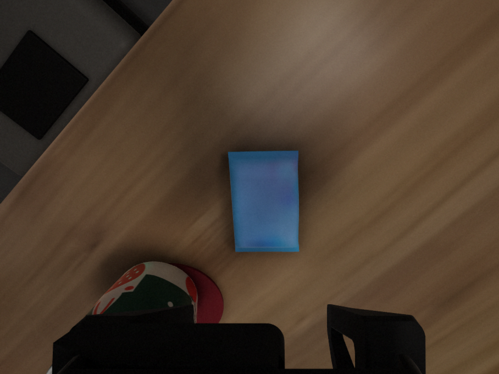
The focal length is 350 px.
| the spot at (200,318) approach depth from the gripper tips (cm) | 13.2 |
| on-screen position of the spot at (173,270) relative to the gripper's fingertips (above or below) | above |
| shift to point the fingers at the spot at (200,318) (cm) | left by 6.3; down by 6.5 |
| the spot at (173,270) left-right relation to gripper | left |
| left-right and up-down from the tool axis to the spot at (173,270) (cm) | left by 7.8; down by 1.1 |
